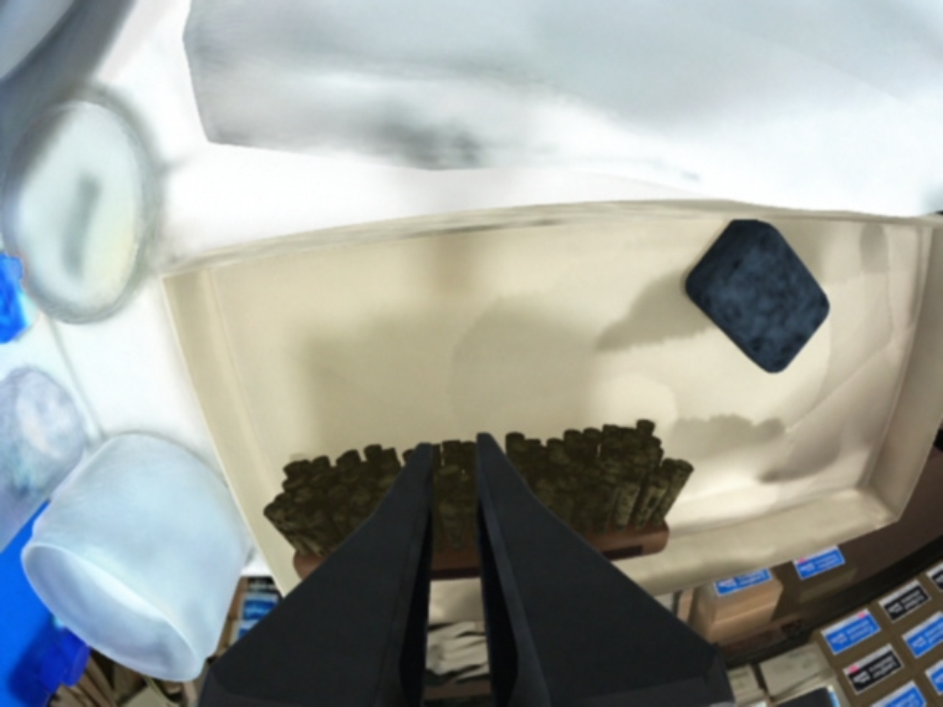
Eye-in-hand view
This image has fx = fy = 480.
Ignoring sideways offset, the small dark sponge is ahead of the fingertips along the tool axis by 42 millimetres.
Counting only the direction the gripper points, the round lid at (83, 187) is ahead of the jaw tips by 76 millimetres.
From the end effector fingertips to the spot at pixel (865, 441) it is 234 millimetres.
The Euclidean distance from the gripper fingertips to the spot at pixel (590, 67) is 100 millimetres.
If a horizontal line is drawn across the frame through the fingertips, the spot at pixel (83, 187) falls above it.
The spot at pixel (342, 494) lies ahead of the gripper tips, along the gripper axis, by 28 millimetres.
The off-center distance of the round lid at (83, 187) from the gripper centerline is 147 millimetres to the left.
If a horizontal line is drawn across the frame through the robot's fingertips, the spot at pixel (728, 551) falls below it.
